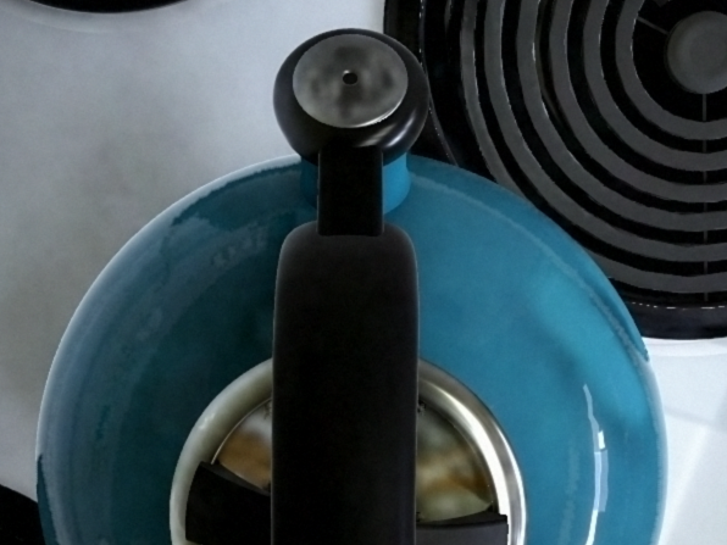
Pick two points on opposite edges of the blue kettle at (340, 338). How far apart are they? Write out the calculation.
Actual size ~ 16.9 cm
Endpoints: (62, 338), (641, 338)
Size in the image = 641 - 62 = 579 px
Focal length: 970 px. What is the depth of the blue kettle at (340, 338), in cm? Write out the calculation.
Depth = focal length * actual size / size in the image = 970 * 16.9 / 579 = 28.3 cm
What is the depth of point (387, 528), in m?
0.177
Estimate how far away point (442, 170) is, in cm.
29.0
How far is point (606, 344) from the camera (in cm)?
27.5
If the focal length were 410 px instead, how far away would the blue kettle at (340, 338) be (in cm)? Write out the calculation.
Depth = focal length * actual size / size in the image = 410 * 16.9 / 579 = 12.0 cm
